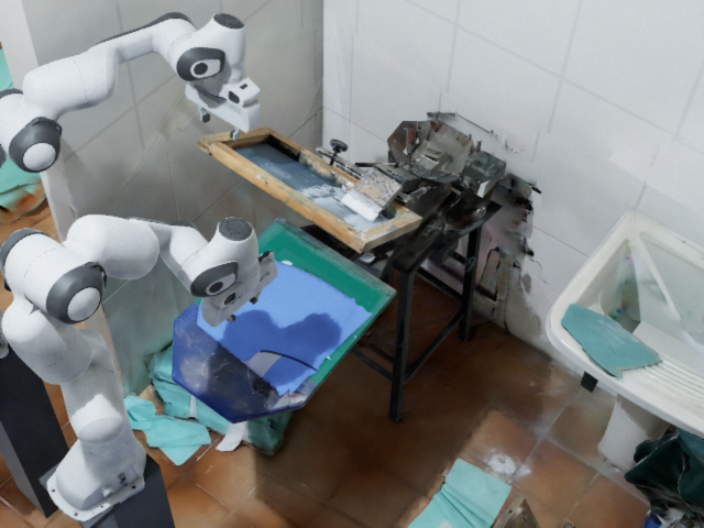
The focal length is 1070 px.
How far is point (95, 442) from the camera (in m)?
2.069
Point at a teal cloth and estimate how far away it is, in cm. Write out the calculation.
Location: (605, 345)
Edges: (565, 313), (638, 368)
Size in pixels = sqrt((638 - 565)**2 + (368 - 313)**2) = 91 px
Actual size ~ 22.4 cm
Depth = focal length * actual size / size in pixels = 1070 * 22.4 / 91 = 263.4 cm
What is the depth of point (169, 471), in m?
3.338
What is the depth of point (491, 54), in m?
2.890
